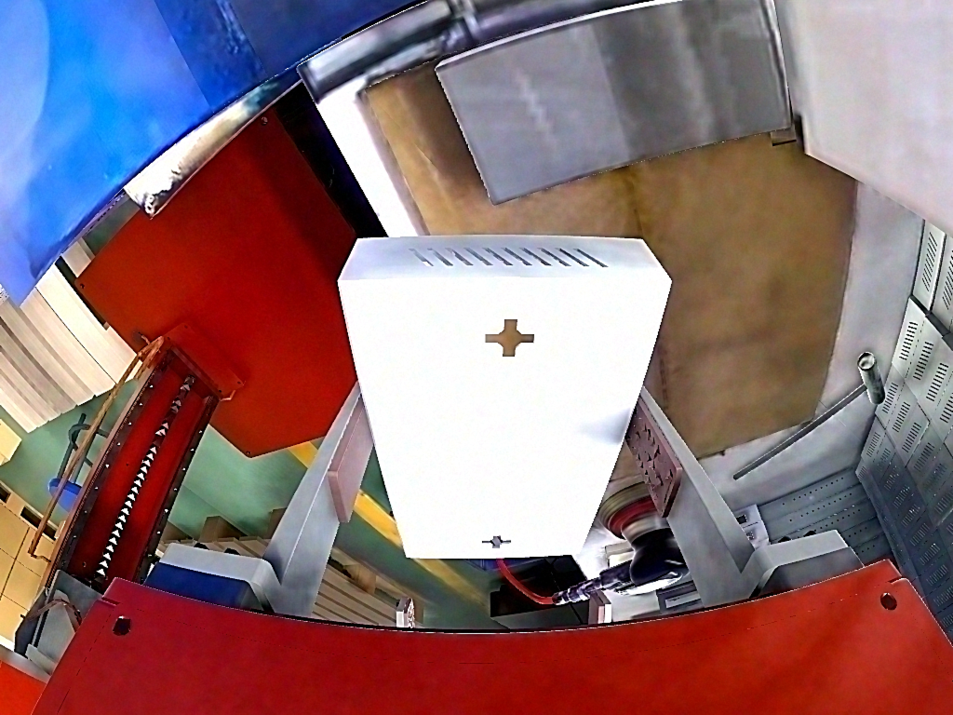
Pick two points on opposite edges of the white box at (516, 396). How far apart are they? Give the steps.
Physical span ≈ 9.1 cm
Edge pixels: (362, 396), (638, 396)
Apparent span = 638 - 362 = 276 px
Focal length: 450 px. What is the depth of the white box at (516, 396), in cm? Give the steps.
Distance = focal length × physical span / apparent span = 450 × 9.1 / 276 = 14.8 cm
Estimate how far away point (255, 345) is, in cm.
72.7
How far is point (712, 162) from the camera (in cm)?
23.1
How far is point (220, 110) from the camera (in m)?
0.305
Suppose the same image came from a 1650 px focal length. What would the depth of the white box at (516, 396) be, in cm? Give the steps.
Distance = focal length × physical span / apparent span = 1650 × 9.1 / 276 = 54.4 cm
